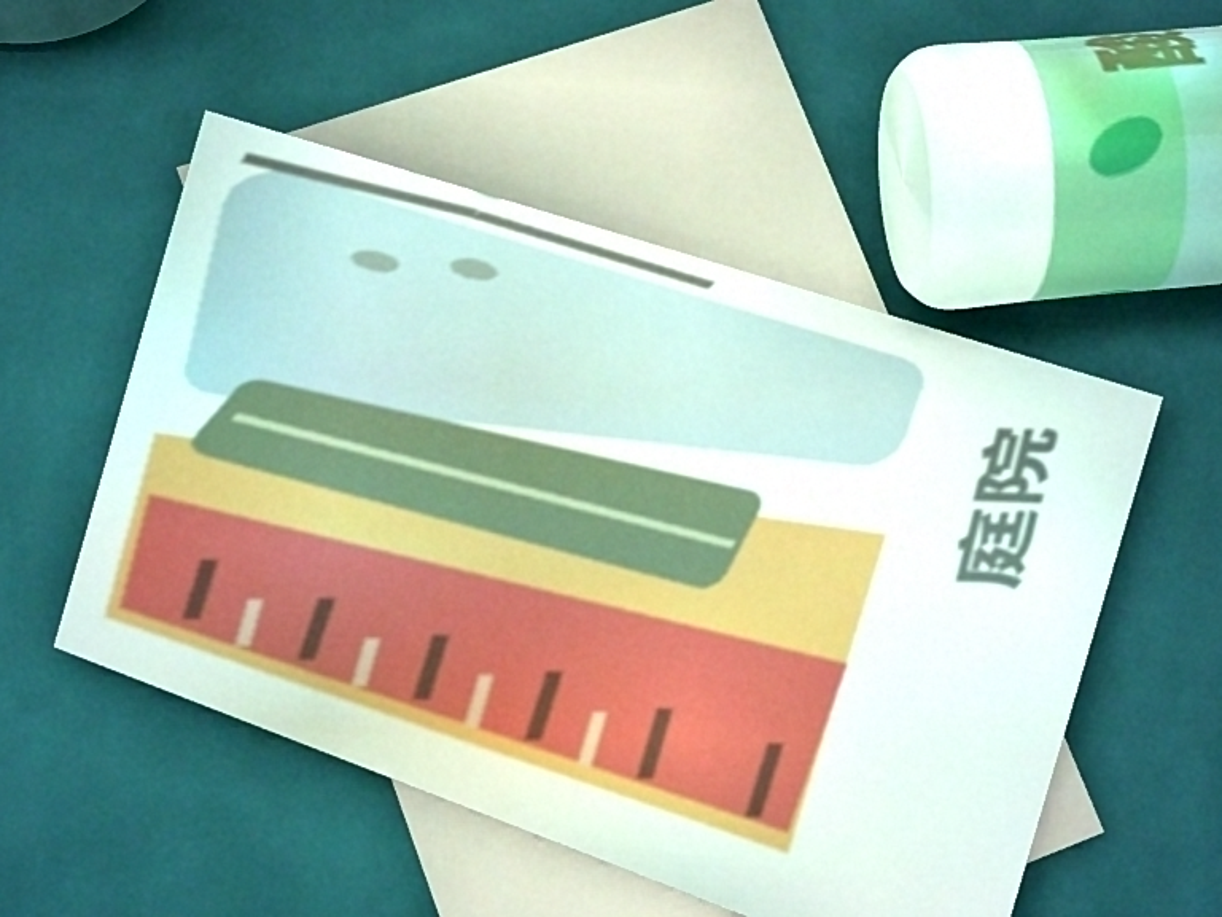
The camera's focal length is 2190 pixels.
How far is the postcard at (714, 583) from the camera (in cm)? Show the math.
True size ~ 13.9 cm
Endpoints: (121, 406), (1075, 692)
Apparent size = sqrt((1075 - 121)**2 + (692 - 406)**2) = 996 px
Distance from the camera = focal length * true size / apparent size = 2190 * 13.9 / 996 = 30.6 cm
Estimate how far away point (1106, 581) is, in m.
0.308
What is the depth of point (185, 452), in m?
0.307
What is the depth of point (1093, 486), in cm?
31.3
